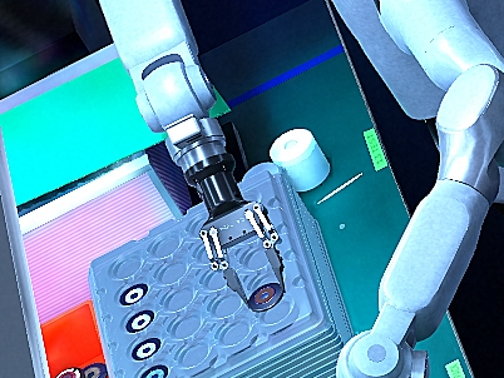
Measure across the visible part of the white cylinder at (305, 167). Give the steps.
Physical span ≈ 8.9 cm
Endpoints: (283, 134), (318, 186)
Span in pixels = sqrt((318 - 283)^2 + (186 - 134)^2) = 63 px
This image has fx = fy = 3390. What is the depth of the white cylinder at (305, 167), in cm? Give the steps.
Depth = focal length * physical span / span in pixels = 3390 * 8.9 / 63 = 478.9 cm
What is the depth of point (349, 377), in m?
3.90
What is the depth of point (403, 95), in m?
4.61
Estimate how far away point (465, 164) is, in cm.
400.7
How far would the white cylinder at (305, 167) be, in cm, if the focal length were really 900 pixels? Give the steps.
Depth = focal length * physical span / span in pixels = 900 * 8.9 / 63 = 127.1 cm
